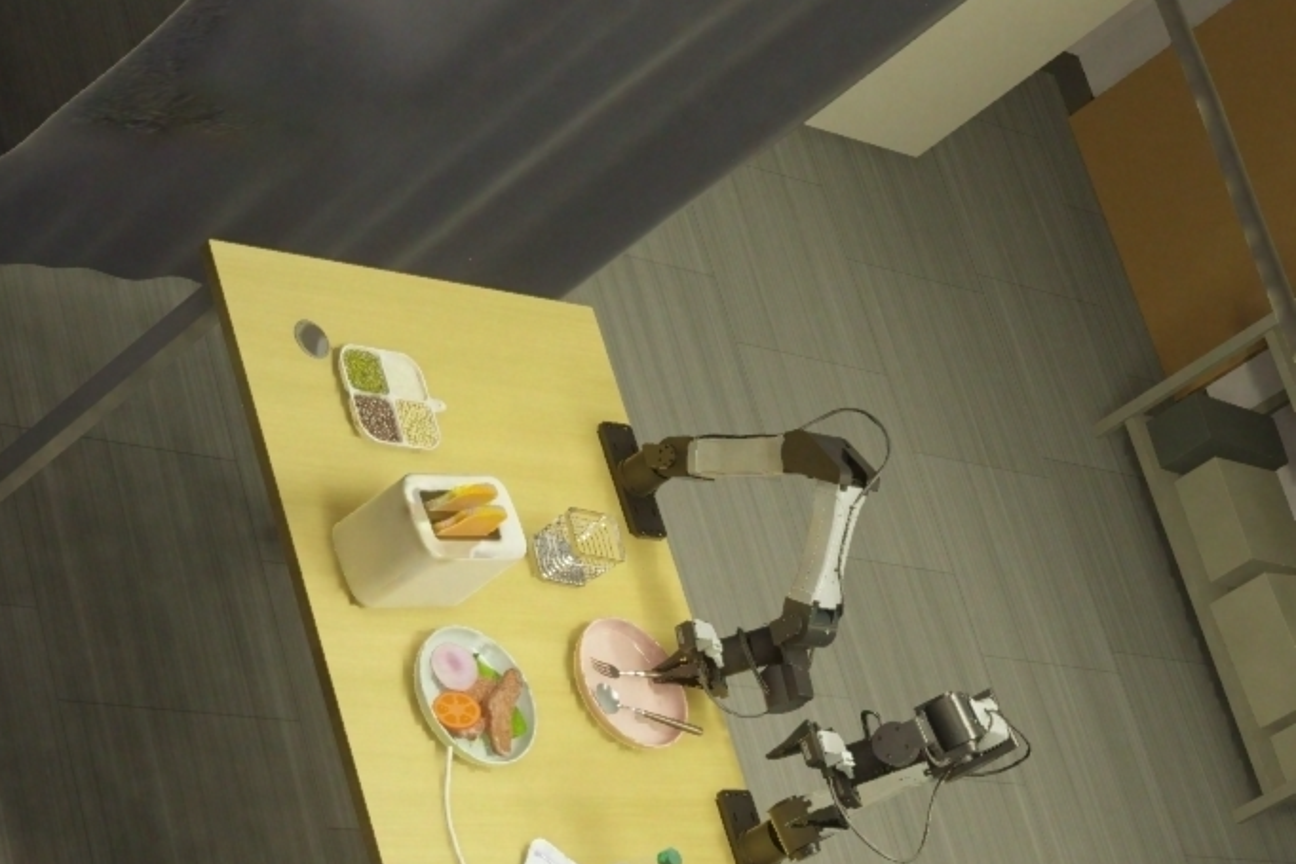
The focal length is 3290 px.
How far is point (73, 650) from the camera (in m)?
5.12
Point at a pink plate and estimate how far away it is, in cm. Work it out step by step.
Pixel: (639, 730)
Edges: (596, 620), (660, 747)
Apparent size = sqrt((660 - 596)^2 + (747 - 620)^2) = 142 px
Physical size ≈ 20.8 cm
Distance from the camera = focal length * physical size / apparent size = 3290 * 20.8 / 142 = 481.9 cm
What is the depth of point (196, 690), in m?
5.26
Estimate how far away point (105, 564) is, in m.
5.25
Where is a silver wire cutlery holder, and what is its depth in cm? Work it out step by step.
Pixel: (552, 570)
Edges: (534, 573), (617, 521)
Apparent size = sqrt((617 - 534)^2 + (573 - 521)^2) = 98 px
Physical size ≈ 14.8 cm
Distance from the camera = focal length * physical size / apparent size = 3290 * 14.8 / 98 = 496.9 cm
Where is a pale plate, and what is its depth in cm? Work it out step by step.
Pixel: (481, 646)
Edges: (422, 644), (527, 749)
Apparent size = sqrt((527 - 422)^2 + (749 - 644)^2) = 148 px
Physical size ≈ 21.5 cm
Distance from the camera = focal length * physical size / apparent size = 3290 * 21.5 / 148 = 477.9 cm
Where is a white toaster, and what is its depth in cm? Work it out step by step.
Pixel: (371, 545)
Edges: (353, 595), (503, 488)
Apparent size = sqrt((503 - 353)^2 + (595 - 488)^2) = 184 px
Physical size ≈ 26.4 cm
Distance from the camera = focal length * physical size / apparent size = 3290 * 26.4 / 184 = 472.0 cm
